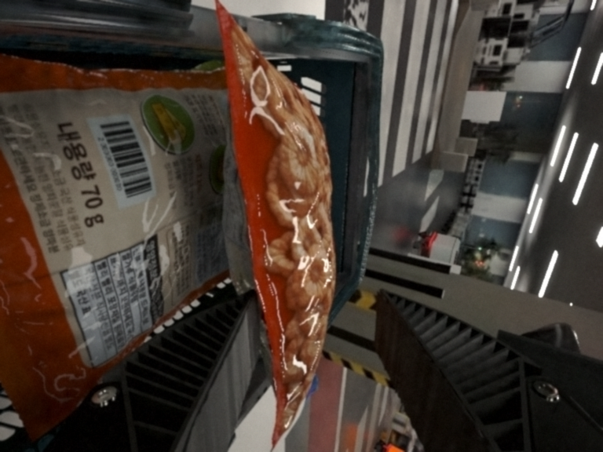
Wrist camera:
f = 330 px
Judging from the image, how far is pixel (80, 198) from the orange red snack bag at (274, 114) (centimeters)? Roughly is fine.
9 centimeters.
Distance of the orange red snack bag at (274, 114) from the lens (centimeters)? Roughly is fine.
11 centimeters.
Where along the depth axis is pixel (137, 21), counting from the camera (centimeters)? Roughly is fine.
9 centimeters.
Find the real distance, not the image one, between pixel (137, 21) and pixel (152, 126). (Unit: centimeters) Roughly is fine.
8 centimeters.
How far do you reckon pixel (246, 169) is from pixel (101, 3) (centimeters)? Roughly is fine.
5 centimeters.
